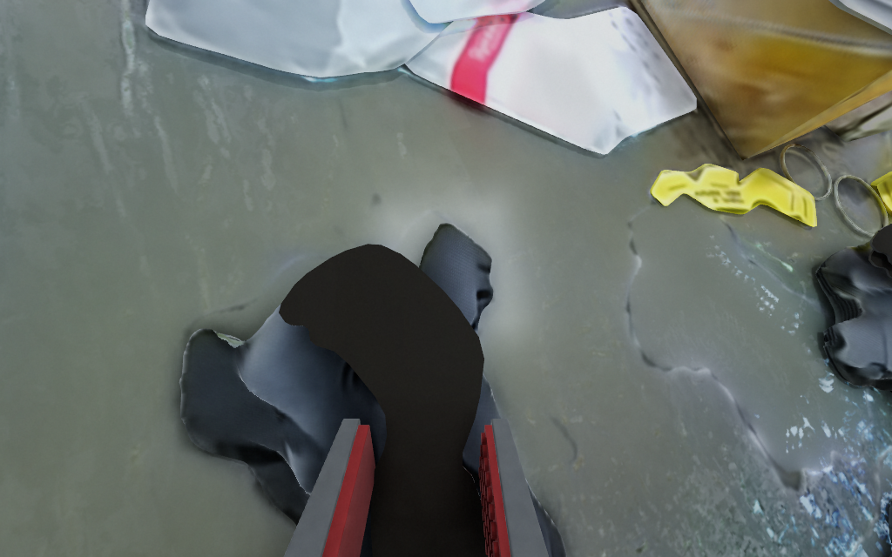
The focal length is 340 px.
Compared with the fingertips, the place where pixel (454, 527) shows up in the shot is lower.
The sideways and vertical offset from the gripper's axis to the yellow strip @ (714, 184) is 21.1cm right and 4.0cm up.
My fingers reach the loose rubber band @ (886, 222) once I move 37.6cm right, 0.6cm up and 20.9cm forward.
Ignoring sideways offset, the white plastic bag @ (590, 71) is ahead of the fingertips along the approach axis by 24.0cm.
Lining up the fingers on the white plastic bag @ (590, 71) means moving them 11.8cm right and 11.7cm up.
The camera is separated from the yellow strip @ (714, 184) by 25.7cm.
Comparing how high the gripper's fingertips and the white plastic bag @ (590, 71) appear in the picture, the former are lower.
